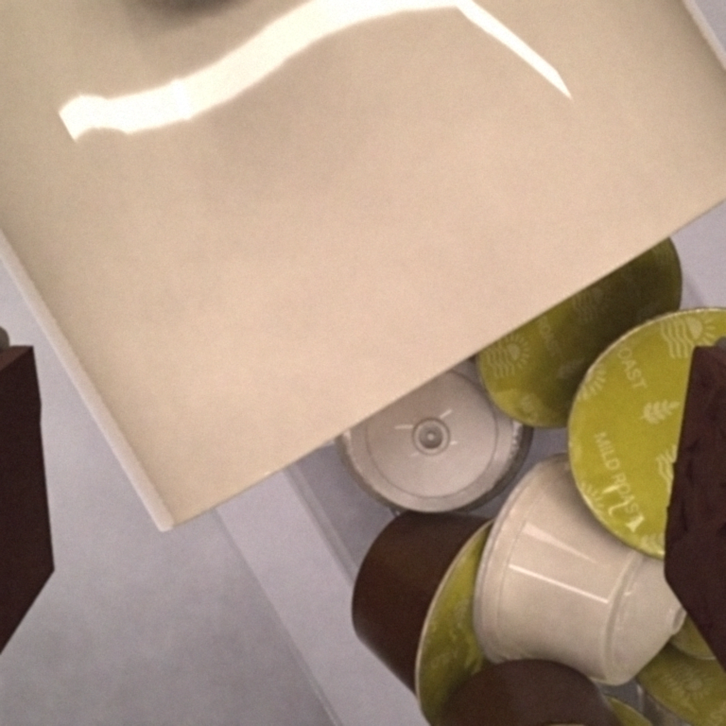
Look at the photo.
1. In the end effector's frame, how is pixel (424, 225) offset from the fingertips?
1 cm to the right, then 2 cm up, then 4 cm forward
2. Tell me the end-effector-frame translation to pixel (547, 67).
3 cm to the right, then 4 cm up, then 4 cm forward
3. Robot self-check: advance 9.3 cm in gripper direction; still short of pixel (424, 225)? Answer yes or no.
no
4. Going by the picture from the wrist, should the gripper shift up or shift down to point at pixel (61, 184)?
up
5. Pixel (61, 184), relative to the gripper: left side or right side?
left
